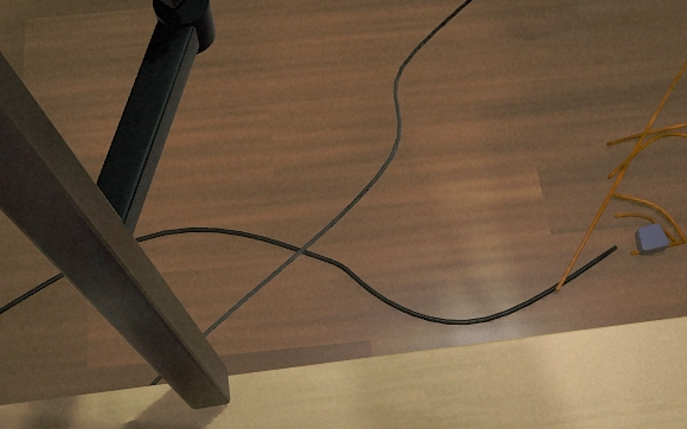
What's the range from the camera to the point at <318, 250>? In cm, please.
164
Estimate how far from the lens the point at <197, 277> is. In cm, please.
162
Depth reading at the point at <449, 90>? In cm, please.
178
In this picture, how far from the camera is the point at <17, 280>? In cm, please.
162
